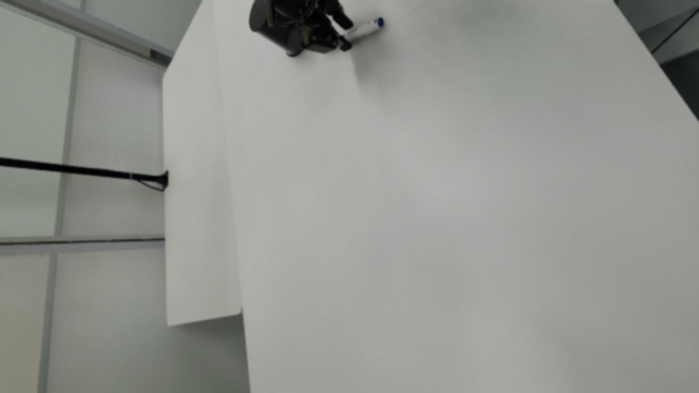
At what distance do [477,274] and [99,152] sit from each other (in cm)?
144.4

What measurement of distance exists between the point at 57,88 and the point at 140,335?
41.24 inches

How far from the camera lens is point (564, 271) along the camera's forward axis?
0.271 m

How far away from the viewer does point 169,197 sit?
110.5cm

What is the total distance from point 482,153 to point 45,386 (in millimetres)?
1280

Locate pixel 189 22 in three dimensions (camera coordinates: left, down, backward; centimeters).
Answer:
(89.4, -97.3, -143.9)

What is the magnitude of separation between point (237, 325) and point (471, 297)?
119.0cm

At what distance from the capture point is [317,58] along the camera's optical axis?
1.820 feet

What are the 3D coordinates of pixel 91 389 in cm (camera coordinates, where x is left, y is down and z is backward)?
(80.7, 60.3, -80.5)

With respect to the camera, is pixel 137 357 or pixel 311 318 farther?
pixel 137 357

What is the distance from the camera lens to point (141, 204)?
1.108 meters

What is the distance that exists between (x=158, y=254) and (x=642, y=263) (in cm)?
136.3

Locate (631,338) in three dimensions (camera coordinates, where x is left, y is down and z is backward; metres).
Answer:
(-0.260, 0.131, -0.237)

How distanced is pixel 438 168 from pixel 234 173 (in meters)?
0.599

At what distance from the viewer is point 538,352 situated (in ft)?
0.914

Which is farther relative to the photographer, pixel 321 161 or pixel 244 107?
pixel 244 107

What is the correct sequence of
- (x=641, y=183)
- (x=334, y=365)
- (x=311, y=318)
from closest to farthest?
(x=641, y=183) → (x=334, y=365) → (x=311, y=318)

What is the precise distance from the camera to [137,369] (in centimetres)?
89.6

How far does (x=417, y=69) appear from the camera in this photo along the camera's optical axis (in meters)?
0.400

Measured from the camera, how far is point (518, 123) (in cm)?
30.9

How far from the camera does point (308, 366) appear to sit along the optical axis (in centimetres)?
49.4

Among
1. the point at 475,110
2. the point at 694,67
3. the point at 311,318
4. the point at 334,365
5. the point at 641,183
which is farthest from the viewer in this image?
the point at 694,67

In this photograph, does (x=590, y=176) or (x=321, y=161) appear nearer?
(x=590, y=176)
